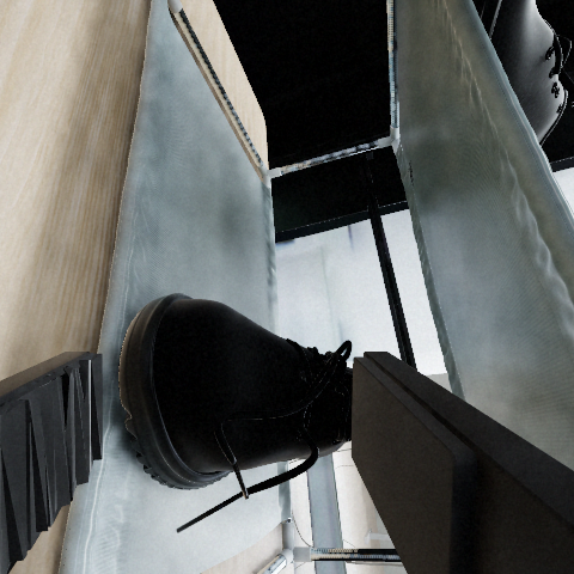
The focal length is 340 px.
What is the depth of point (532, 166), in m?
0.124
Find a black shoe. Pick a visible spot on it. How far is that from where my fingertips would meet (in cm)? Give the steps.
Where the fingertips would meet: at (226, 406), depth ≈ 8.9 cm
Black shoe: at (233, 405), depth ≈ 15.2 cm
Ahead = object depth - fingertip depth = 15.2 - 8.9 = 6.3 cm
Right of the fingertips ≈ -0.2 cm
Down from the fingertips ≈ 2.2 cm
Total distance = √(ahead² + right² + down²) = √(6.3² + (-0.2)² + 2.2²) = 6.7 cm
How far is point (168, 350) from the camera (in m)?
0.137
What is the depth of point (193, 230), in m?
0.271
